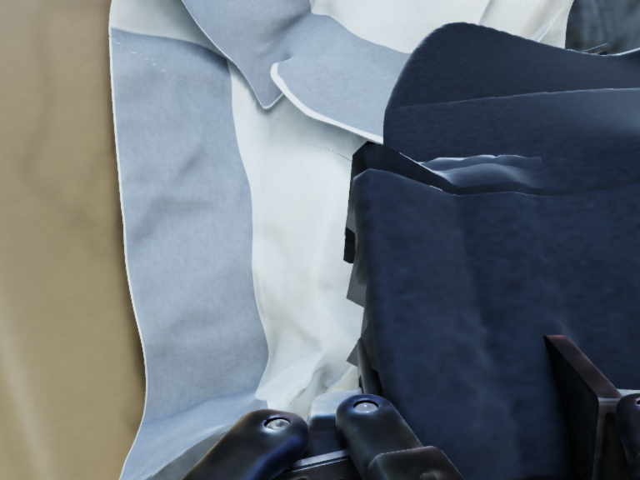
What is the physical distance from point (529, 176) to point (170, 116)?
0.829 ft

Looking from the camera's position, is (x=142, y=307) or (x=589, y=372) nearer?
(x=589, y=372)

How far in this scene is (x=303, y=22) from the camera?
17.49 inches

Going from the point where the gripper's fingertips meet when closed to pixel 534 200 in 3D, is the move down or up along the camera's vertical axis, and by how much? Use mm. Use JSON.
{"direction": "up", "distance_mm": 47}

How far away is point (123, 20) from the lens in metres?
0.38

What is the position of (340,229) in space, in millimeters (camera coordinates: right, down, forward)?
(12, -6, 370)

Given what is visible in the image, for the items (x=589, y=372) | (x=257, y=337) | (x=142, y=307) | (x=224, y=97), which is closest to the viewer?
(x=589, y=372)

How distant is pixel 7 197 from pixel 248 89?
0.17 metres

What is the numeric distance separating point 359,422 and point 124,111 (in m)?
0.31

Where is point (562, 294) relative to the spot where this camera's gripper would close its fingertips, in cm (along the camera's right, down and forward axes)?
(3.2, -1.9, 0.8)

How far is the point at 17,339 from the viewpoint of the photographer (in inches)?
13.24

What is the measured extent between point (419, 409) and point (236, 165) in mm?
304

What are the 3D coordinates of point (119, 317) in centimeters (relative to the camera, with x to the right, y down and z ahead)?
(-12.3, 4.8, 37.1)

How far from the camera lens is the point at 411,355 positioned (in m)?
0.13

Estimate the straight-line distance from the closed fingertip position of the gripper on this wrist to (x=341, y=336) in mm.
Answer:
191

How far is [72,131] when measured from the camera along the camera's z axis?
14.16 inches

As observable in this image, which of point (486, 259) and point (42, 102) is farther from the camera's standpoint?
point (42, 102)

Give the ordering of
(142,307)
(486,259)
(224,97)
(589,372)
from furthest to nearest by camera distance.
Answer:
(224,97) → (142,307) → (486,259) → (589,372)

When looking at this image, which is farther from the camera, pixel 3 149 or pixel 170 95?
pixel 170 95

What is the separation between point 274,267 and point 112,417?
0.436 ft

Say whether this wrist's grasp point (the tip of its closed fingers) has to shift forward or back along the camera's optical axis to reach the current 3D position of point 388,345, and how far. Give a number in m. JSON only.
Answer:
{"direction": "back", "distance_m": 0.036}

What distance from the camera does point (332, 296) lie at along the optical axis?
0.37 metres

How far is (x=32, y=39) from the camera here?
1.142ft

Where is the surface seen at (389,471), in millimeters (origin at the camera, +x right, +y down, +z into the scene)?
(11, 35, 91)

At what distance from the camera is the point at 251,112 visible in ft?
1.39

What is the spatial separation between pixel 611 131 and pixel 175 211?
26.0 centimetres

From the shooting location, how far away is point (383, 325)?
134mm
